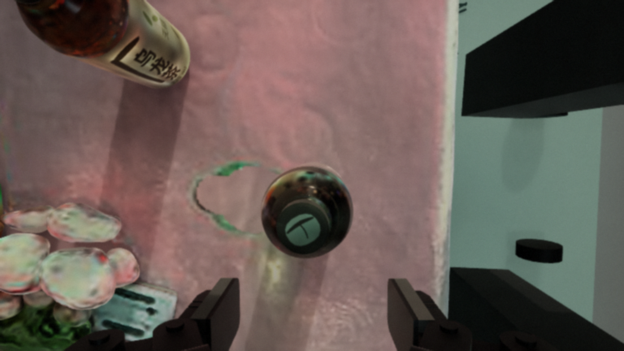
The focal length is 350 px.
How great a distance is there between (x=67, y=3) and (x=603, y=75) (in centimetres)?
52.8

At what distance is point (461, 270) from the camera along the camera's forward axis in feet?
2.676

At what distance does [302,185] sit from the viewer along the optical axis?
212 mm

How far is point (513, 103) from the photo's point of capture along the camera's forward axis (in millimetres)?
594

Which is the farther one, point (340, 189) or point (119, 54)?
point (119, 54)

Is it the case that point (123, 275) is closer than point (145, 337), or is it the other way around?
point (123, 275)

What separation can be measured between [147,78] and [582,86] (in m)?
0.508

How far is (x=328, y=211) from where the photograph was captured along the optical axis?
7.98 inches

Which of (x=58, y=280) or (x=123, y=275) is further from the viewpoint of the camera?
(x=123, y=275)

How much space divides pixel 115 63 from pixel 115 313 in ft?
0.878

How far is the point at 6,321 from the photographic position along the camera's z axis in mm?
351

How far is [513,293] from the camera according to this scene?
0.690 metres

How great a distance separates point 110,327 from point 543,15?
0.713 metres

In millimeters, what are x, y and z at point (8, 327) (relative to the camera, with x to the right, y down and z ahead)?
(-304, 153, 347)

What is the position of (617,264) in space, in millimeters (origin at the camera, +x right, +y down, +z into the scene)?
(977, 285, 1110)

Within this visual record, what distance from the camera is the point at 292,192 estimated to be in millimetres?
211

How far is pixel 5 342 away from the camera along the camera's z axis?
1.148ft
